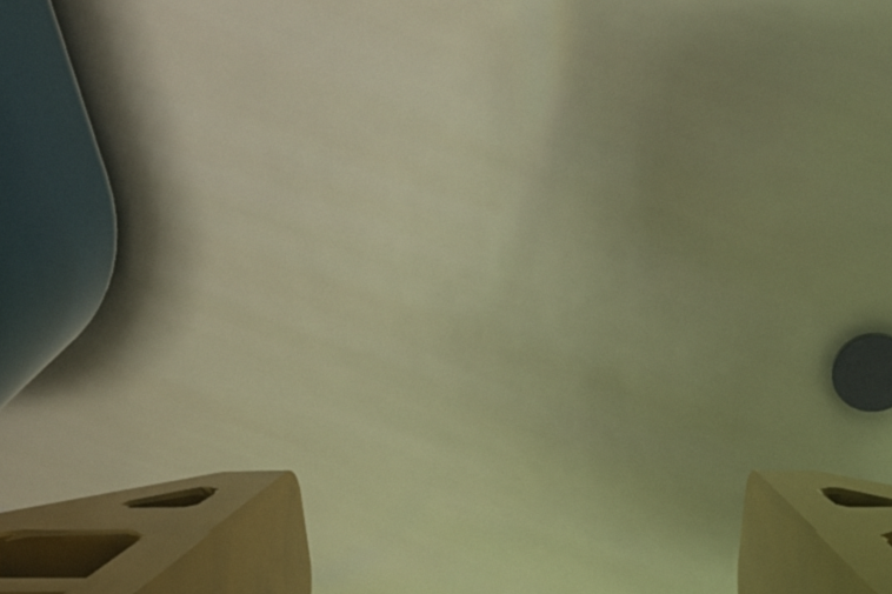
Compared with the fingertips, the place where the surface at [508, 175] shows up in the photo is higher.
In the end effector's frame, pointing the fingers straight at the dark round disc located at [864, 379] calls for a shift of 2.9 in to the right and 2.7 in down.
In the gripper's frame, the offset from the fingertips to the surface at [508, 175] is 0.3 in to the left, 1.0 in down and 6.6 in forward.
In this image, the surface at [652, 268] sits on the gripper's right.
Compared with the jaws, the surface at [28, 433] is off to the left.
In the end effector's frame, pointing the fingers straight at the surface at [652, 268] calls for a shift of 1.0 in to the right and 1.8 in down.
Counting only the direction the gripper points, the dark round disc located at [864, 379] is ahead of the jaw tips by 5.8 in.
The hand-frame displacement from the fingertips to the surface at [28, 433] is 5.5 in to the left, 4.0 in down and 7.0 in forward.
